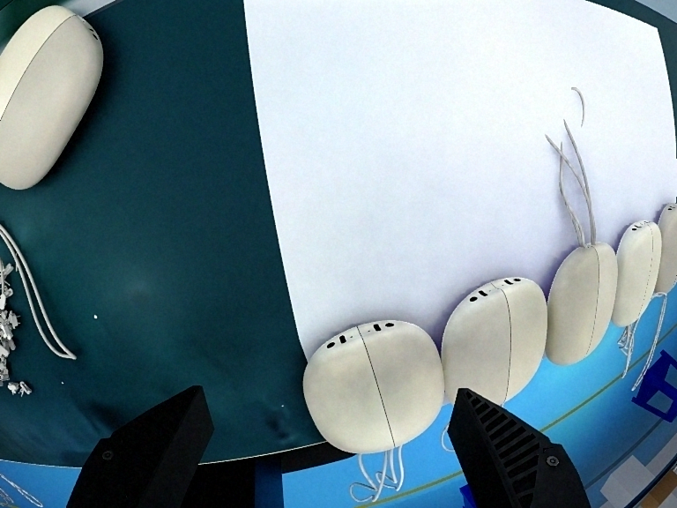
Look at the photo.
**Question:** At what distance from the camera does pixel (67, 448) appear?
a) 183 millimeters
b) 975 millimeters
c) 559 millimeters
d) 320 millimeters
**Answer:** a)

**Question:** How far is pixel (55, 165) from pixel (25, 221)?
a) 30 millimeters
b) 45 millimeters
**Answer:** b)

**Question:** Which lies at the greater depth: pixel (63, 111) or pixel (55, 165)?
a) pixel (63, 111)
b) pixel (55, 165)
**Answer:** b)

**Question:** I want to know how far pixel (162, 11) is from pixel (37, 242).
a) 299 millimeters
b) 156 millimeters
**Answer:** b)

**Question:** What is the direct line distance between pixel (95, 343) and pixel (63, 111)?
a) 142 millimeters
b) 85 millimeters
**Answer:** a)

**Question:** Distance of pixel (95, 343) from the lens?
a) 275 millimeters
b) 165 millimeters
**Answer:** b)

